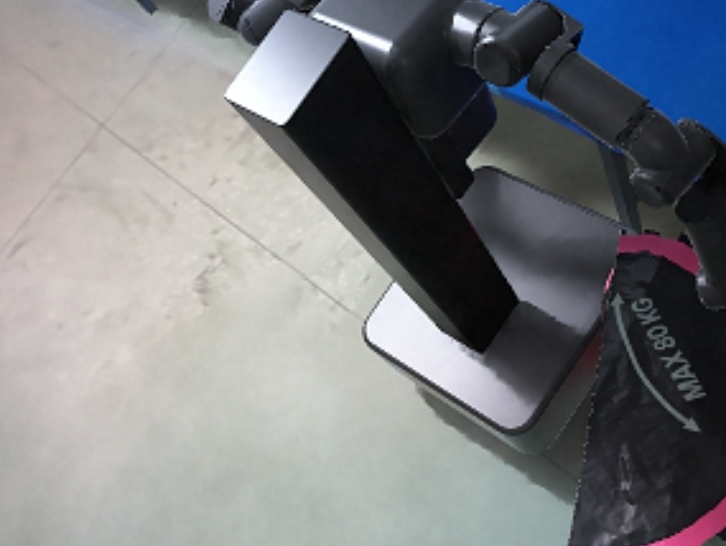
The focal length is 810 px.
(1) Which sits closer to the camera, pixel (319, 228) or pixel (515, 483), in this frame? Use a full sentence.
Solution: Out of pixel (319, 228) and pixel (515, 483), closest to the camera is pixel (515, 483).
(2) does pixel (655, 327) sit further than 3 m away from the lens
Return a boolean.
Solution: False
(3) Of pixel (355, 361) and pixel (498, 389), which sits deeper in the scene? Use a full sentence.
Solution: Comparing pixel (355, 361) with pixel (498, 389), the object at greater depth is pixel (355, 361).
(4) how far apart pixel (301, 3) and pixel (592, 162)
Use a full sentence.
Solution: The direct distance between pixel (301, 3) and pixel (592, 162) works out to 1.3 m.
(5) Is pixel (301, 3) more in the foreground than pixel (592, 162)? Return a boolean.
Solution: True
